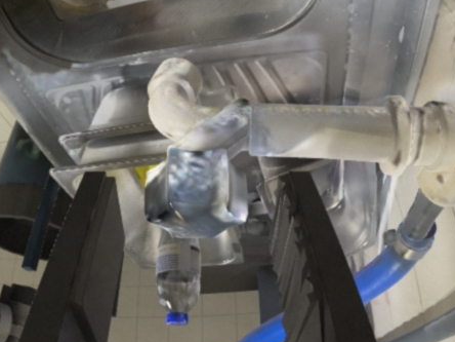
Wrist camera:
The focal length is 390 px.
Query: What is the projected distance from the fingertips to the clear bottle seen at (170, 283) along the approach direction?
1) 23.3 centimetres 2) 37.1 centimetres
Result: 1)
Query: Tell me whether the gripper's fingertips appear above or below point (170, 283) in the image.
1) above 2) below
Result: 1)
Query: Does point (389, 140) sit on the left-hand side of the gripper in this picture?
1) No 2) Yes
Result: 1)
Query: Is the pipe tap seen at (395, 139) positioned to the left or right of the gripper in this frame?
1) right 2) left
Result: 1)
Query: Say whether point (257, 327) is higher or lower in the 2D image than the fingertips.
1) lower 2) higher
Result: 1)
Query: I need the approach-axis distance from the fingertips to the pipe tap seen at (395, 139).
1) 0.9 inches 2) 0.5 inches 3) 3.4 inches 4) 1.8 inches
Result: 2)
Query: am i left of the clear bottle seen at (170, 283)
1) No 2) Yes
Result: 1)
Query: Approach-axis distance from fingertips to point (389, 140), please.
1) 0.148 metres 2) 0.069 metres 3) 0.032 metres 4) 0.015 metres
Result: 4)
